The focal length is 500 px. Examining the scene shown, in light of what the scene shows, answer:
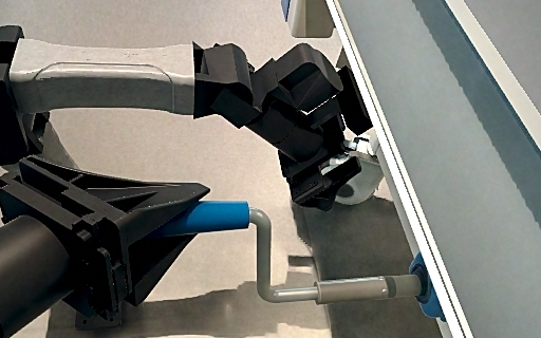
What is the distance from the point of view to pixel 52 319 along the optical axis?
806 mm

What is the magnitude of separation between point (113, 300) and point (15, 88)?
0.970 ft

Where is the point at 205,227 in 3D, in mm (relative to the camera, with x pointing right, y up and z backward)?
(-45, -41, -348)

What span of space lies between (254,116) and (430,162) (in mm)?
272

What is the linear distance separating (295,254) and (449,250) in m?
0.64

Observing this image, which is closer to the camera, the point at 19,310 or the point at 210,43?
the point at 19,310

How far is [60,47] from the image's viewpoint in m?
0.53

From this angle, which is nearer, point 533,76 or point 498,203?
point 533,76

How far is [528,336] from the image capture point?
0.24 m

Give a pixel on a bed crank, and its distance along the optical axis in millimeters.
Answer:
(229, 216), 350 millimeters

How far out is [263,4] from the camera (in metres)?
1.46

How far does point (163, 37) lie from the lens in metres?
1.31

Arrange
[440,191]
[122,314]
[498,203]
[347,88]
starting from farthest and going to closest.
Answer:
[122,314] > [347,88] > [440,191] > [498,203]

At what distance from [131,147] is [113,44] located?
1.160ft

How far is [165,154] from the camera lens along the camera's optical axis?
1055 millimetres

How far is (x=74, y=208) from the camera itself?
0.30 m

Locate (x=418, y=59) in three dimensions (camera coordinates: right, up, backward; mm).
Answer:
(99, 73, -338)

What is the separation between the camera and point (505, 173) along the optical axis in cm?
25.2
